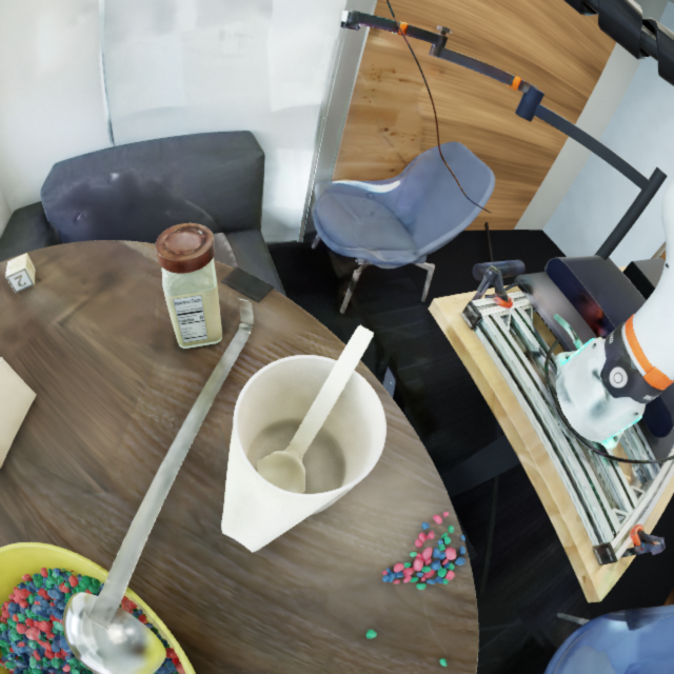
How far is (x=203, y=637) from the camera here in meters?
0.161

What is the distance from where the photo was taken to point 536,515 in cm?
127.7

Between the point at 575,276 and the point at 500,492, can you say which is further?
the point at 500,492

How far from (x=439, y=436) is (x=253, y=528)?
1425 millimetres

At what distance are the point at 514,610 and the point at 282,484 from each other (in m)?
1.517

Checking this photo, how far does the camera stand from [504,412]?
0.496 m

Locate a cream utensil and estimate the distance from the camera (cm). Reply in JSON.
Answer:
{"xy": [281, 463], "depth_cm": 23.1}

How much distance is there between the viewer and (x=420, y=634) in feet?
0.611

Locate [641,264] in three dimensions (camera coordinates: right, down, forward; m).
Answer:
(0.910, -0.215, 0.731)

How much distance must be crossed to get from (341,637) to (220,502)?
135mm

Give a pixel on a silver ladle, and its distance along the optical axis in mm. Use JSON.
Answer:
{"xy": [102, 630], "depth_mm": 97}

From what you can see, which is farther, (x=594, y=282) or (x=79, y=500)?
(x=594, y=282)

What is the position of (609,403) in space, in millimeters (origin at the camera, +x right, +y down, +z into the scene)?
(379, 93, 370)

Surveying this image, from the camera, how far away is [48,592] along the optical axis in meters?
0.119

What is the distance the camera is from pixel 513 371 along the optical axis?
20.03 inches

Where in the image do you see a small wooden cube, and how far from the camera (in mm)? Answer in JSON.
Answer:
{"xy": [18, 280], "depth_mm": 274}

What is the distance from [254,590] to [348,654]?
0.275 ft

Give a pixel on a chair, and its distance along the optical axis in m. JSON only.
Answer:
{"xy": [433, 207], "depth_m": 1.691}

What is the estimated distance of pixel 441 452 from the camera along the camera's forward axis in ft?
4.587

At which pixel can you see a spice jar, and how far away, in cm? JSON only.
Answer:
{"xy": [193, 305], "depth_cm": 25.3}

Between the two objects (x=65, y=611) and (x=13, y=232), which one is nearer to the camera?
(x=65, y=611)

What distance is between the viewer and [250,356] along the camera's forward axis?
30.4 centimetres
